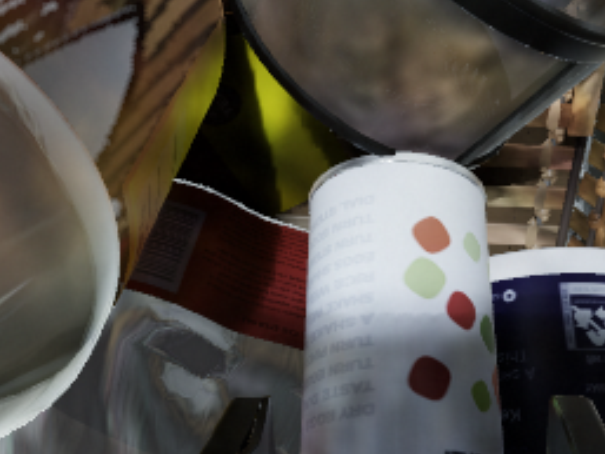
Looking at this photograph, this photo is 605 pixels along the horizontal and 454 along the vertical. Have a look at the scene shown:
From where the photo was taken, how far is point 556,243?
0.834 ft

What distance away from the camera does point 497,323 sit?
16.9cm

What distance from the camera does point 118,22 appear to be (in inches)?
5.37

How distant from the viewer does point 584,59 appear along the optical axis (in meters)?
0.138

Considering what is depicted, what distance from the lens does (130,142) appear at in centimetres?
12.4

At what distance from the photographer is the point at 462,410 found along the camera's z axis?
136mm

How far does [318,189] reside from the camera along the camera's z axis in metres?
0.170
